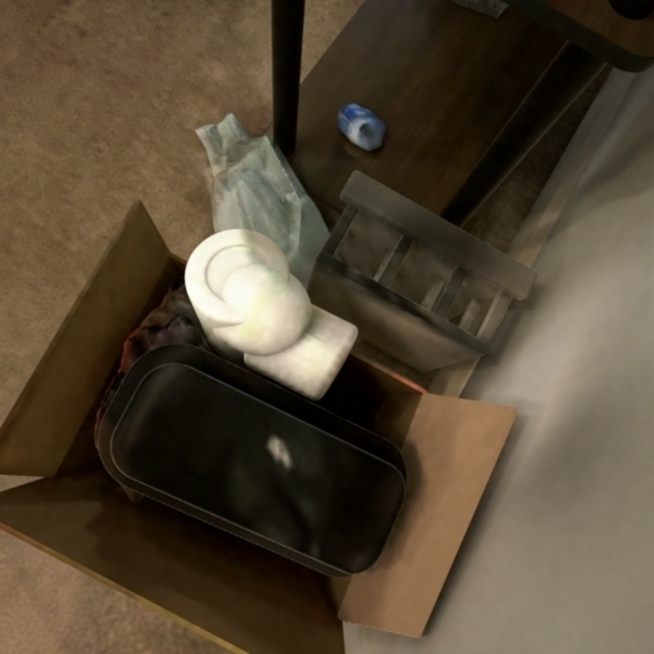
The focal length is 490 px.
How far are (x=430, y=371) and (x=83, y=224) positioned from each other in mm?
476

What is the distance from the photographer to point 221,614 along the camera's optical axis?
326 millimetres

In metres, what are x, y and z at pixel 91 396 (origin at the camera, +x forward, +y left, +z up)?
(0.405, 0.196, -0.058)

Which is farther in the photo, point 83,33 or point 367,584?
point 83,33

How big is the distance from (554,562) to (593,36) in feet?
0.927

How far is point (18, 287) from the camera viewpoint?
58.7 centimetres

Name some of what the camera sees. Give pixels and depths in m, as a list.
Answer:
- black case [228, 446]: 0.315 m

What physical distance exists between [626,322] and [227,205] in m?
0.428

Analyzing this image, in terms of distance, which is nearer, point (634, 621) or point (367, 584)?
point (634, 621)

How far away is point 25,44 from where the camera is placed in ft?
2.107

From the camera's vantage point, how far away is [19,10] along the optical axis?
0.650 metres

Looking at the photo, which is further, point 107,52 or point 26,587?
point 107,52

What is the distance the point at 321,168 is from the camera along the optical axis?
62.8 cm

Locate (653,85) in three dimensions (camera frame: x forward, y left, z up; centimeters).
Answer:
(55.3, -37.1, 27.5)

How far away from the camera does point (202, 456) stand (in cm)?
31.2

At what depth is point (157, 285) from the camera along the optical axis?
17.35 inches

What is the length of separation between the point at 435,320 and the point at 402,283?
6.46 inches

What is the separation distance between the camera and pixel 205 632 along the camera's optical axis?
0.982 feet
